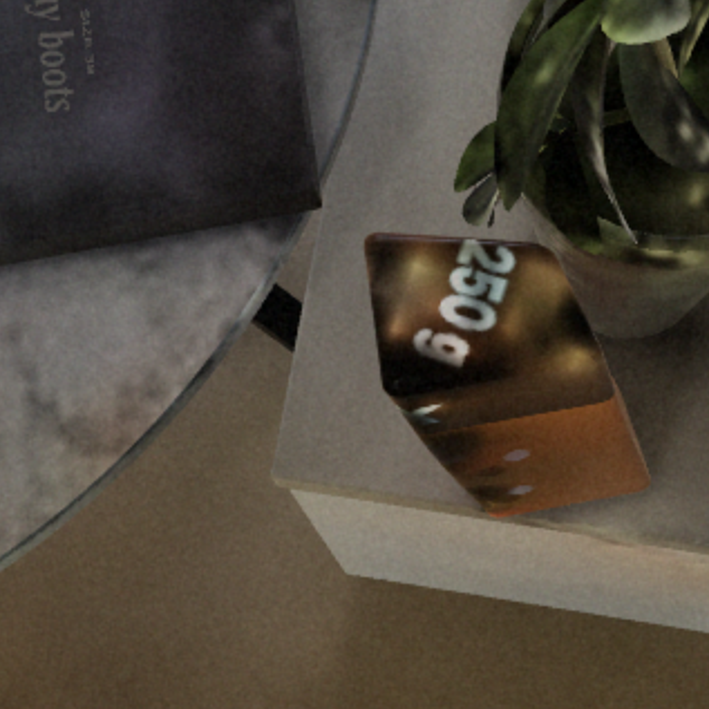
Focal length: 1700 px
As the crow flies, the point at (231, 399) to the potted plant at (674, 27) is 117.5 cm.
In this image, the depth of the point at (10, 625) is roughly 171.6 cm.
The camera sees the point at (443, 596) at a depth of 168.8 cm.
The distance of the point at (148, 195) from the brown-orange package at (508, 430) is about 26.0 cm.
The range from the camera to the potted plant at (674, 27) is 62.6 cm.
